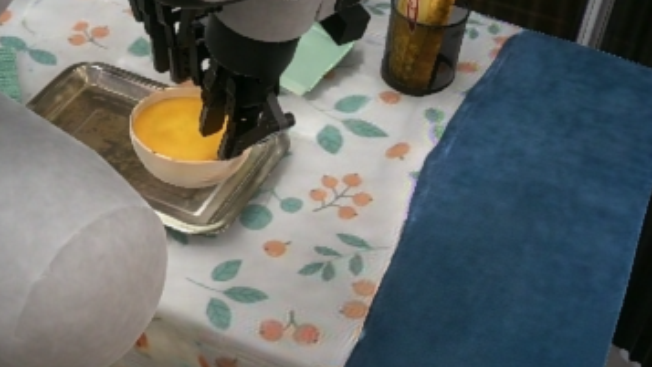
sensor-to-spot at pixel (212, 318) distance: 93 cm
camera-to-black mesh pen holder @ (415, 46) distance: 116 cm
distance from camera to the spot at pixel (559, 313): 99 cm
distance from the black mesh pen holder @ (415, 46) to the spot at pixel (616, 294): 33 cm
